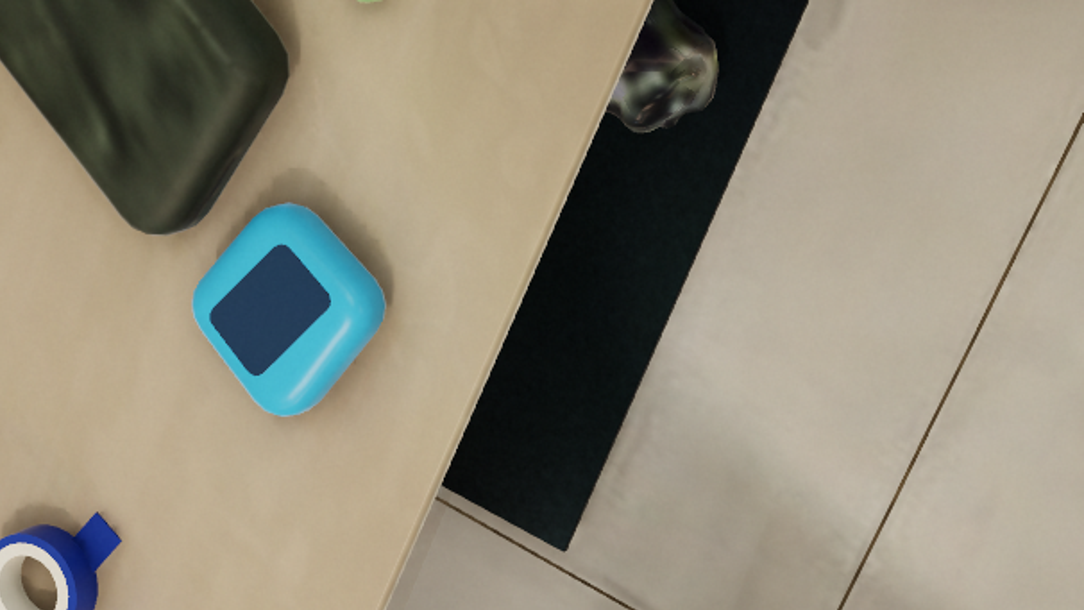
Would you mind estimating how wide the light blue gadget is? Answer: My estimate is 6.8 centimetres.
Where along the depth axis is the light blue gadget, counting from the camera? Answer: It's 98.9 centimetres away.
